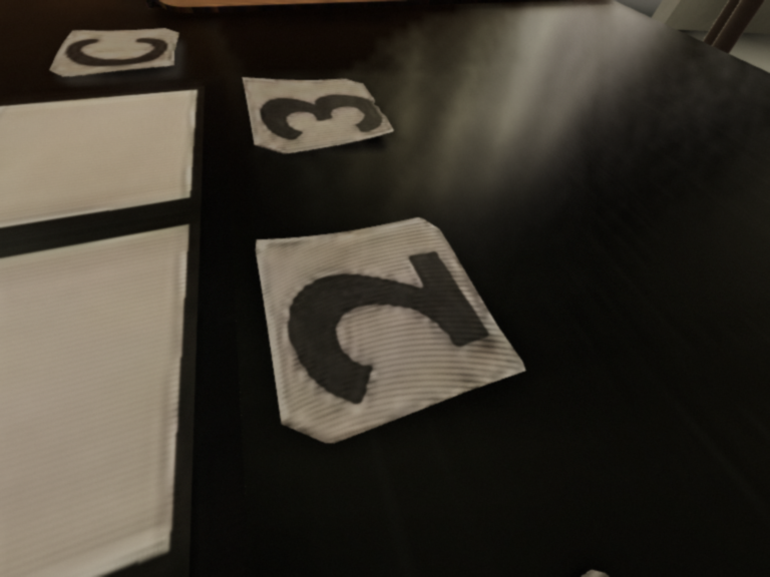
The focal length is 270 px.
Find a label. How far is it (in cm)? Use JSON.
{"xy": [387, 303], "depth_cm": 8.1}
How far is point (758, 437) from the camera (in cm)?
6.8
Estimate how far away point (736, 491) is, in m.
0.062
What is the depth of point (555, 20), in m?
0.224
